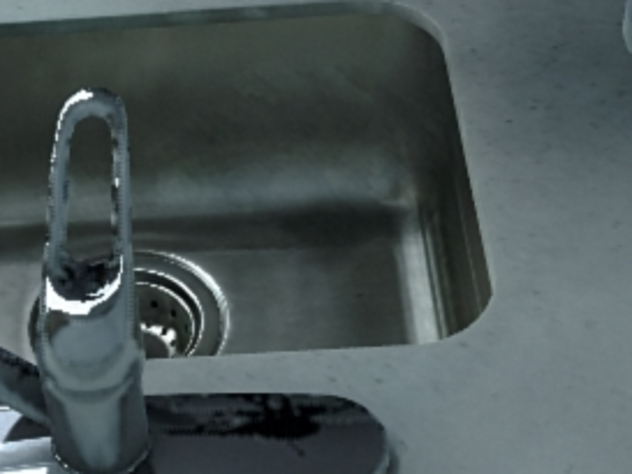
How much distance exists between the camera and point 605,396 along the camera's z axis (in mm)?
849

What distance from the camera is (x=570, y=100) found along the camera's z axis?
0.993 metres

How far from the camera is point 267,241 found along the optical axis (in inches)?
44.50

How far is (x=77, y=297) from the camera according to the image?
29.55 inches

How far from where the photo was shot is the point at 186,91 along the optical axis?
1107 millimetres

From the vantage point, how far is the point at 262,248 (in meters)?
1.126

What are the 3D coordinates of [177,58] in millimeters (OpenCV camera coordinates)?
(-84, -108, 1088)

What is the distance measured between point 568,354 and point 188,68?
339 mm

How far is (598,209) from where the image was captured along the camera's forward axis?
0.935 m

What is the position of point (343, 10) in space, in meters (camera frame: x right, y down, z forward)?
(0.016, -0.133, 1.061)

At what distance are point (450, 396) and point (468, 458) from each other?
0.121 ft

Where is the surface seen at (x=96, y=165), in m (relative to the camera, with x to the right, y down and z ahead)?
(-0.140, -0.046, 1.141)

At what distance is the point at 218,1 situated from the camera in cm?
105.7

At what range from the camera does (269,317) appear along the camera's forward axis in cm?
108.6
